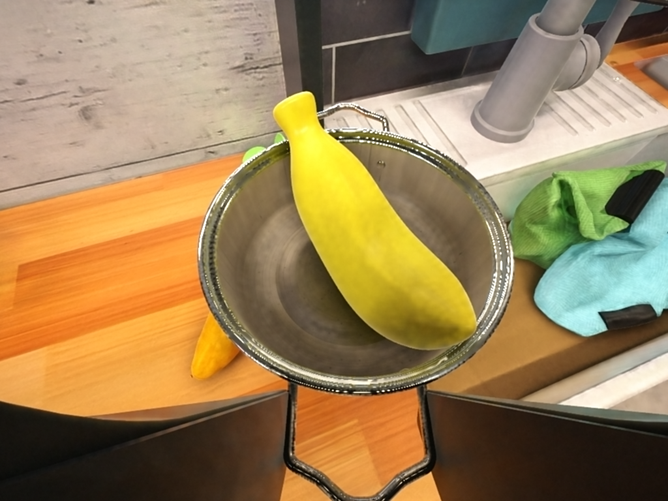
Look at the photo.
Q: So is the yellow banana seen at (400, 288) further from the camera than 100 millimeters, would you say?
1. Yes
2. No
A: 2.
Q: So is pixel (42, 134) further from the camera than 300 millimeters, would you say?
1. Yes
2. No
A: 2.
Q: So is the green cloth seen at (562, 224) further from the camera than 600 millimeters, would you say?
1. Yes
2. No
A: 2.
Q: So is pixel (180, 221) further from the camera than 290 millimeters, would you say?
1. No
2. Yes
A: 1.
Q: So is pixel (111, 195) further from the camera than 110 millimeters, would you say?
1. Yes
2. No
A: 1.
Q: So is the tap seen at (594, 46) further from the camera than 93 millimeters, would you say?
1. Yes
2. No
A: 1.
